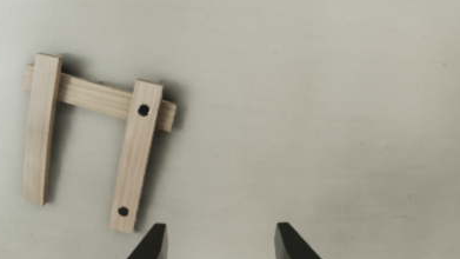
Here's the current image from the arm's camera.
The wooden stick at (145, 134) is located one hundred ten millimetres from the end effector's fingertips.
To line the gripper up with the plain wooden stick at (39, 145), it needs to move one hundred twenty-one millimetres left.
